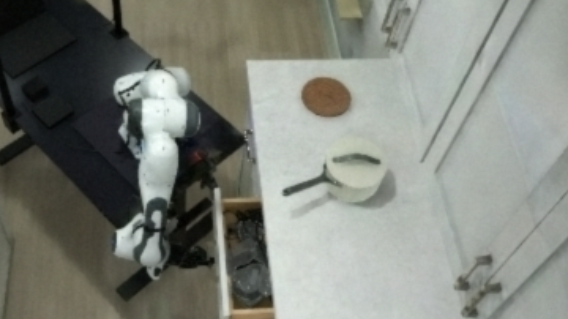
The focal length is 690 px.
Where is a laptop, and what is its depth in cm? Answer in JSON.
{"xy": [26, 46], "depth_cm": 285.0}
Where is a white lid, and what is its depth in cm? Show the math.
Pixel: (352, 160)
Edge pixels: (325, 162), (386, 162)
Size in the image = 386 − 325 = 61 px
Real size ≈ 20.2 cm
Depth = focal length × real size / size in the image = 690 × 20.2 / 61 = 228.5 cm
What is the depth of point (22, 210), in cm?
327.3
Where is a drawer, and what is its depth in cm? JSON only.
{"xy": [231, 307], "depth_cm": 218.0}
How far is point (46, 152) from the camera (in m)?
2.561
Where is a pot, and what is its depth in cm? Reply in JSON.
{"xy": [366, 193], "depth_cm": 225.8}
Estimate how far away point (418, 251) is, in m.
2.221
